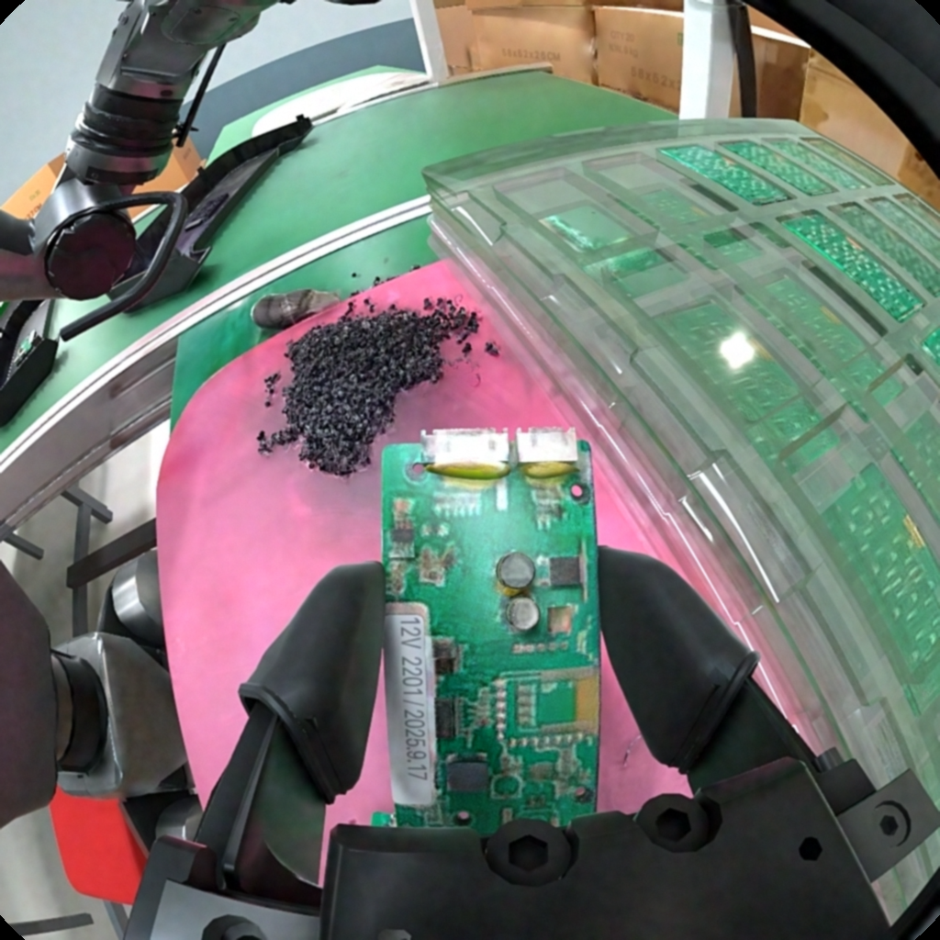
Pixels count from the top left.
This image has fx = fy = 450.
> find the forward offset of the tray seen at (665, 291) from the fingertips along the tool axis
Approximately 111 mm.
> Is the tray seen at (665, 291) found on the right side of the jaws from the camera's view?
yes
